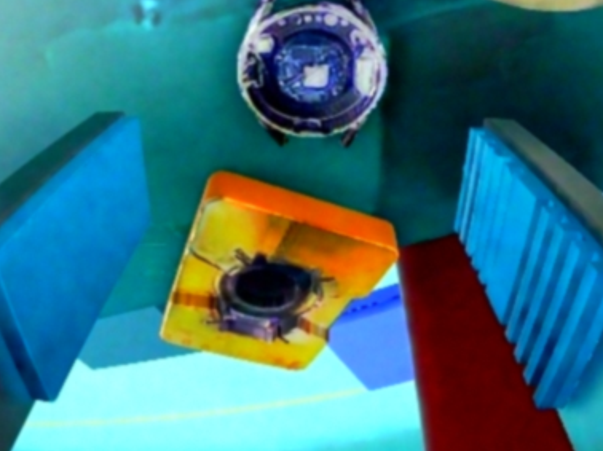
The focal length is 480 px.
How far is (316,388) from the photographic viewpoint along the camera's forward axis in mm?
1796

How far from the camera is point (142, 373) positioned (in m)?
1.747

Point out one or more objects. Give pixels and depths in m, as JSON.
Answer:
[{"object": "orange jig", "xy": [235, 292], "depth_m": 0.200}]

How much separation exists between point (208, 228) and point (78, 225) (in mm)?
105

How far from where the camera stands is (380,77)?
0.130 metres

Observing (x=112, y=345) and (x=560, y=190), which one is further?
(x=112, y=345)

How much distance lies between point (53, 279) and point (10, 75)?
12.1cm

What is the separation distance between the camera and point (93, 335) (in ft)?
2.727

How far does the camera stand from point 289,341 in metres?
0.213

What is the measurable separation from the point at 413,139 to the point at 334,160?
0.091 ft

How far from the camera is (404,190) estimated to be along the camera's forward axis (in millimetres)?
170

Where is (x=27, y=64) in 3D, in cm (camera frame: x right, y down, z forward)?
(-8.8, -5.2, 13.3)

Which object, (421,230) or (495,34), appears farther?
(421,230)

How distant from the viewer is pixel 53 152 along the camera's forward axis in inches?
2.46

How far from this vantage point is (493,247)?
2.72 inches

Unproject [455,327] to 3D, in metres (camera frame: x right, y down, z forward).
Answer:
(0.076, 0.051, 0.228)

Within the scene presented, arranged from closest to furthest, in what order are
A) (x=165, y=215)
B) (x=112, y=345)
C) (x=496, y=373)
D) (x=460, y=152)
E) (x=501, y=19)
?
1. (x=501, y=19)
2. (x=460, y=152)
3. (x=165, y=215)
4. (x=496, y=373)
5. (x=112, y=345)

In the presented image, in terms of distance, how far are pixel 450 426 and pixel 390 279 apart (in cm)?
115.7
